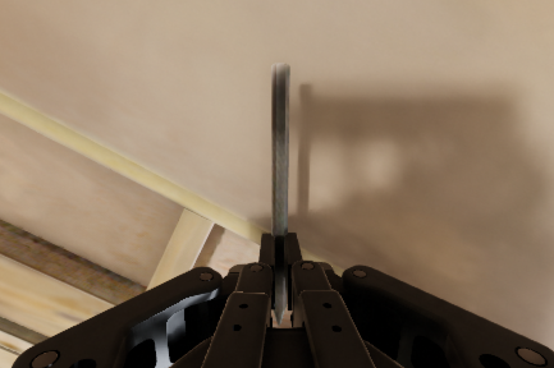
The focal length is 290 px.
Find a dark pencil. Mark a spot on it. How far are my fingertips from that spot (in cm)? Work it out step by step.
Where the fingertips would meet: at (279, 251), depth ≈ 15.5 cm
Dark pencil: at (283, 114), depth ≈ 13.1 cm
Ahead = object depth - fingertip depth = 13.1 - 15.5 = -2.4 cm
Right of the fingertips ≈ 0.1 cm
Down from the fingertips ≈ -6.6 cm
Distance = √(ahead² + right² + down²) = √((-2.4)² + 0.1² + (-6.6)²) = 7.0 cm
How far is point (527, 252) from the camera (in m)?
0.204
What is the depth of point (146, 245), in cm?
24.7
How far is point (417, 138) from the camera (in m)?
0.184
